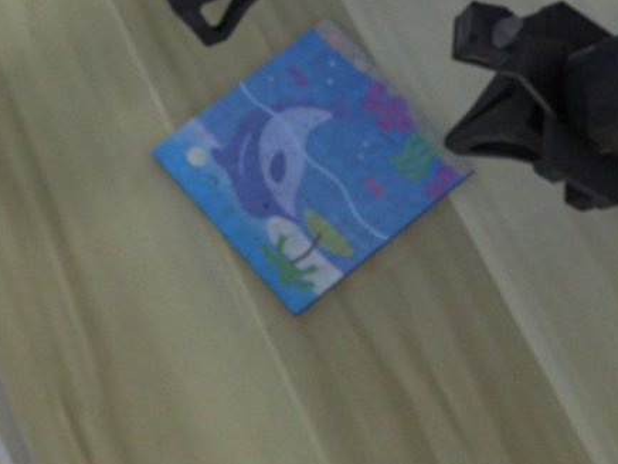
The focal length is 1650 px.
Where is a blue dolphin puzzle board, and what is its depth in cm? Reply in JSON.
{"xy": [425, 128], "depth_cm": 104.3}
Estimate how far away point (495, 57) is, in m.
0.84
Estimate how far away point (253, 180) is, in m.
1.03
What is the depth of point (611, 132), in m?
0.84
